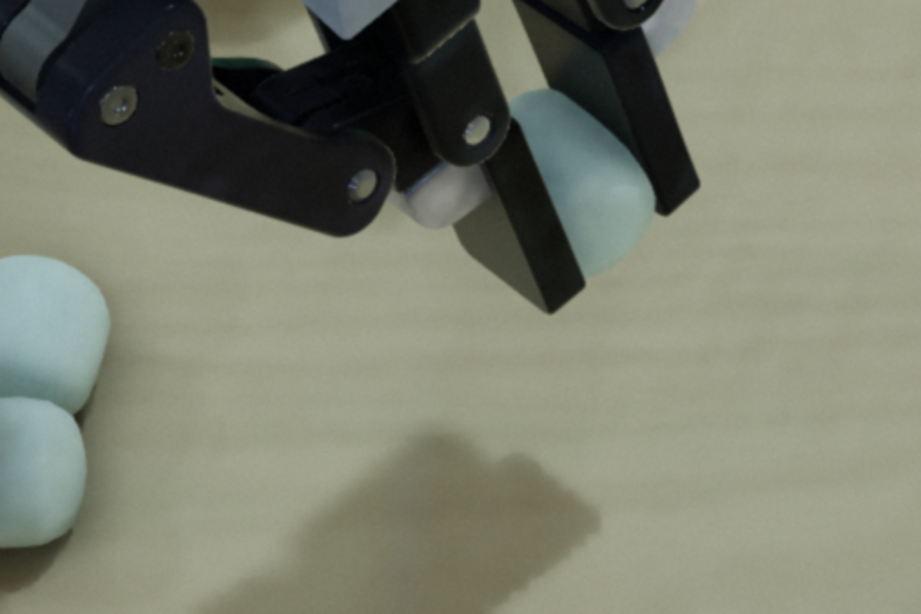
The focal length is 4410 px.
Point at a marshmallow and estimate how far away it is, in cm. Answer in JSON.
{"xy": [15, 468], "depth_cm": 68.2}
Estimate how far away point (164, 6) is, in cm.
54.6
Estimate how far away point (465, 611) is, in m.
0.663
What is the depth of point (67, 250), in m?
0.735
